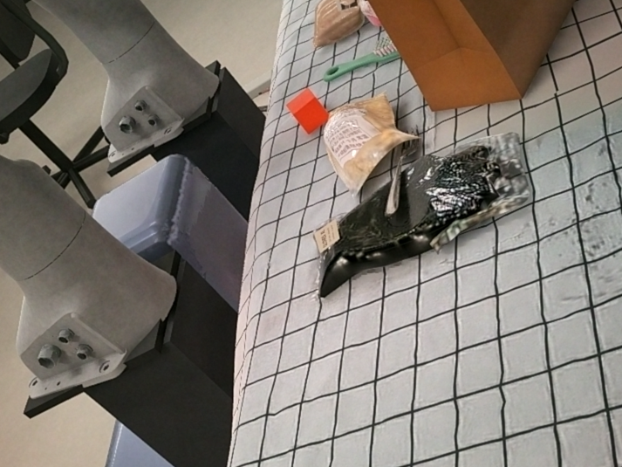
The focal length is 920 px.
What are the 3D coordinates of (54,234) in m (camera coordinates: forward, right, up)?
(0.984, -0.274, -0.001)

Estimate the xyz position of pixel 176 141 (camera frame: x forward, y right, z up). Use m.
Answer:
(1.460, -0.213, 0.145)

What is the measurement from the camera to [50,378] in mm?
1100

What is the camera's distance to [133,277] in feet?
3.44

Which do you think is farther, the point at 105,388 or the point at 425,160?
the point at 105,388

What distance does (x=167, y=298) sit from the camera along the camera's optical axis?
3.503 feet

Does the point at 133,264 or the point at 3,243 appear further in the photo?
the point at 133,264

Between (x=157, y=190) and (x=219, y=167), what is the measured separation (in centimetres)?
22.0

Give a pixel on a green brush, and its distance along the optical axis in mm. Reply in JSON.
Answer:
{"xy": [379, 50], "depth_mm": 1181}

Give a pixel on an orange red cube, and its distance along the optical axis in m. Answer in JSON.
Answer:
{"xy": [311, 120], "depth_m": 1.162}

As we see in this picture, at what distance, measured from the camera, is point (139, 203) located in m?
1.29

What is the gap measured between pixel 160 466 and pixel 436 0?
88.1cm

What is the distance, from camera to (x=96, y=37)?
1367mm

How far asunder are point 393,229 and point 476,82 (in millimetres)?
204

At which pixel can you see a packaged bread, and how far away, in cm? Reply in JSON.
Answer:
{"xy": [331, 28], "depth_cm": 130.3}

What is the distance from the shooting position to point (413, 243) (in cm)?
85.5

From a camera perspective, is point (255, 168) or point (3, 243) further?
point (255, 168)

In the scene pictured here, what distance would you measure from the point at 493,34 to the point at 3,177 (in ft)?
1.69

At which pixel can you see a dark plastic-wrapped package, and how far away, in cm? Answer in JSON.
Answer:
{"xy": [473, 168], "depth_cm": 87.1}

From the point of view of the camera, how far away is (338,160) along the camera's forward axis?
39.57 inches

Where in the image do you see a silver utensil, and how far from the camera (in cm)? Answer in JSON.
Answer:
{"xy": [393, 196], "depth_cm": 89.5}

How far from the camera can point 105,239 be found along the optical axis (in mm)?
1036
